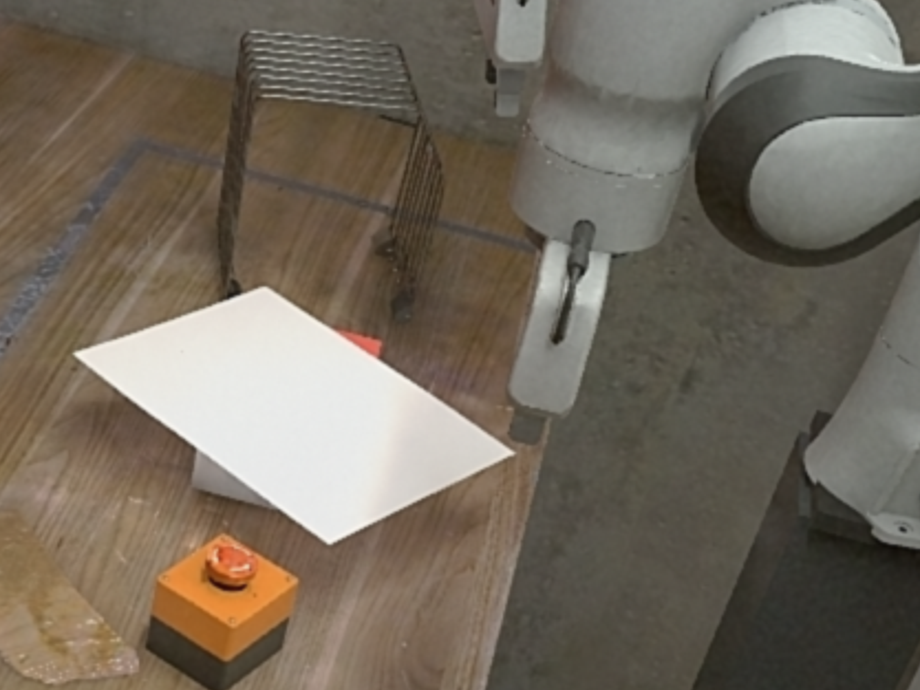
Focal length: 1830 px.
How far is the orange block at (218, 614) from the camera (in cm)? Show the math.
True size ≈ 9.9 cm
Opposite edges: (182, 672), (258, 553)
Size in the image = √((258 − 182)² + (672 − 553)²) = 141 px
Depth = focal length × true size ÷ size in the image = 1830 × 9.9 ÷ 141 = 128.5 cm
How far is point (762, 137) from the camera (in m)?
0.830
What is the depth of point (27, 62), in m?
2.038
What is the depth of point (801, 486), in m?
1.612
